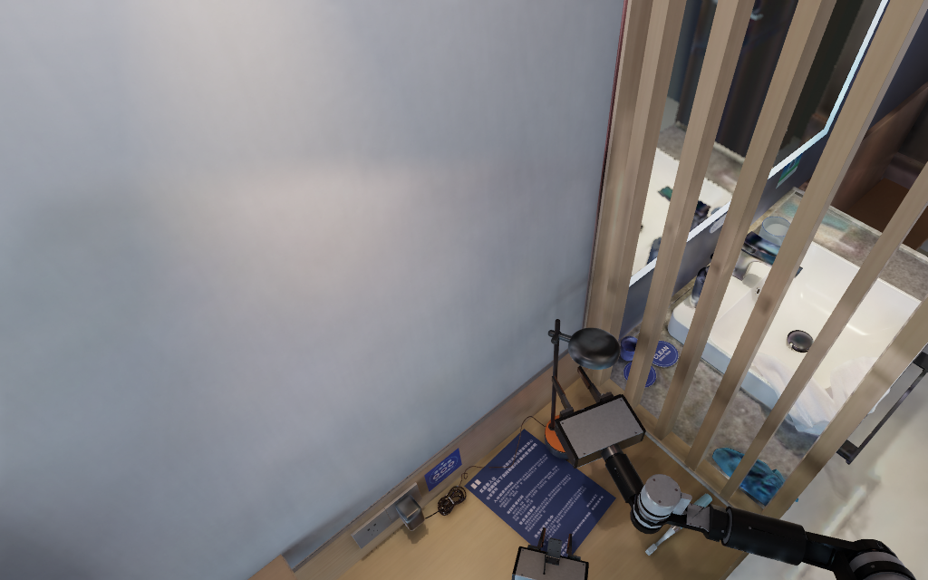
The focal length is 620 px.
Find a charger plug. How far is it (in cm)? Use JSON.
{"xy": [408, 511], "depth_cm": 129.5}
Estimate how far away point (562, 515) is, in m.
1.409
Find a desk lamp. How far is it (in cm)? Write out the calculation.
Location: (600, 344)
Endpoints: (553, 349), (617, 340)
Apparent size = sqrt((617 - 553)**2 + (349 - 340)**2) = 65 px
Real size ~ 12.8 cm
Depth = focal length * real size / apparent size = 620 * 12.8 / 65 = 122.1 cm
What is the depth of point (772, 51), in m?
1.230
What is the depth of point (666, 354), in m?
1.652
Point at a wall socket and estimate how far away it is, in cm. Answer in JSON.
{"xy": [390, 516], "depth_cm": 133.2}
